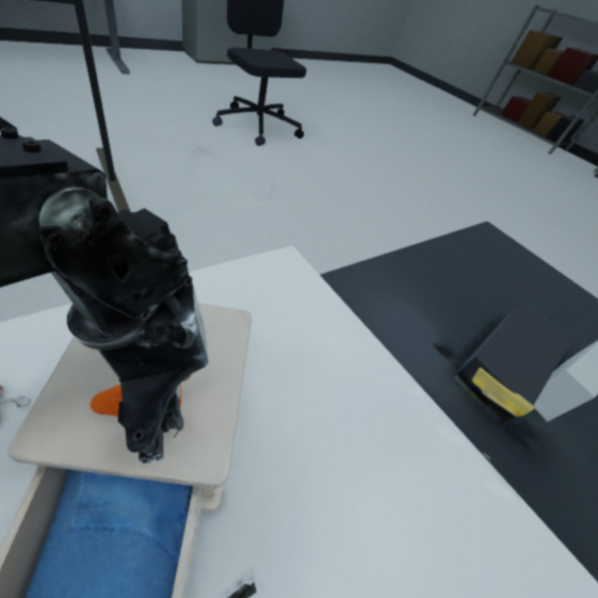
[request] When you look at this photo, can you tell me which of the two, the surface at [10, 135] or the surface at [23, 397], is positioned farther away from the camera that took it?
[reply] The surface at [23, 397].
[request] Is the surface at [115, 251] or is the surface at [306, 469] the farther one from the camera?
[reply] The surface at [306, 469].
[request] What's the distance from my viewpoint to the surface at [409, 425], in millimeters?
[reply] Approx. 427 millimetres.
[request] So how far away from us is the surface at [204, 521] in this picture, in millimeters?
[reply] Approx. 316 millimetres.
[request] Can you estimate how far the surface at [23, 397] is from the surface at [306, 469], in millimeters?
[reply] Approx. 305 millimetres.
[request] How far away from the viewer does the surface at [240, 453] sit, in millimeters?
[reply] Approx. 359 millimetres.
